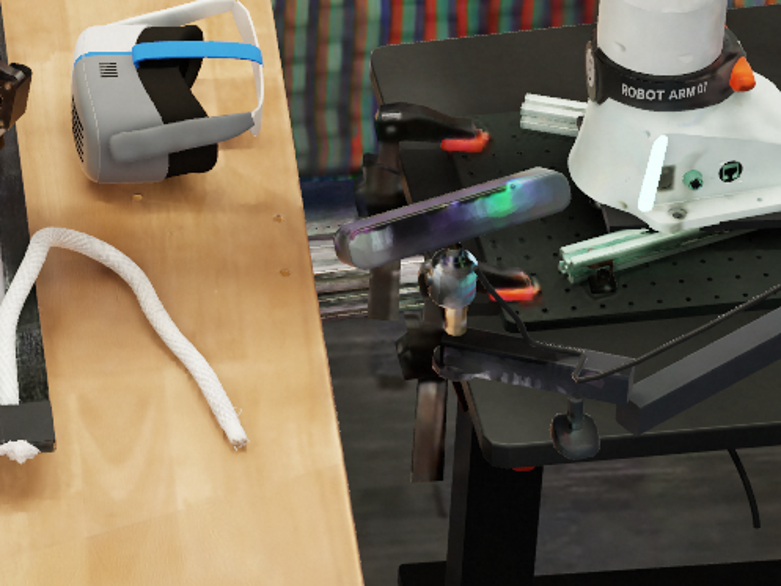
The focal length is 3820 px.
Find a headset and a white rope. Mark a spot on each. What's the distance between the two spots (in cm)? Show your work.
Headset: at (154, 65), depth: about 350.8 cm
White rope: at (153, 303), depth: about 334.1 cm
Gap across the image: about 21.1 cm
Depth gap = 350.8 - 334.1 = 16.7 cm
Straight-line distance = sqrt(gap across the image^2 + depth gap^2) = sqrt(21.1^2 + 16.7^2) = 26.9 cm
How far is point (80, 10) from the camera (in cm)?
375.2
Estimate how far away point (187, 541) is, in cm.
311.7
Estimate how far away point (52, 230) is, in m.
3.357
